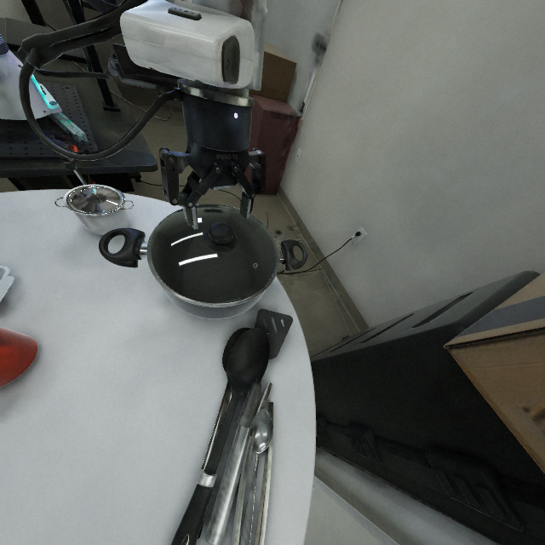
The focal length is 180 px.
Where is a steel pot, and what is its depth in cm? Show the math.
Position in the image: (106, 221)
Edges: (83, 224), (112, 187)
Size in the image = sqrt((112 - 83)^2 + (224 - 187)^2) = 47 px
Real size: about 10.5 cm
Depth = focal length * real size / size in the image = 180 * 10.5 / 47 = 40.2 cm
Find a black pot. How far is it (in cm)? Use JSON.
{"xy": [132, 240], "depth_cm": 31.6}
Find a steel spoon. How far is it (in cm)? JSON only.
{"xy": [262, 421], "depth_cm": 30.4}
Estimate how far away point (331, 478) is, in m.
0.65
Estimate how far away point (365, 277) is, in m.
1.21
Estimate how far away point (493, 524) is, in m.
0.33
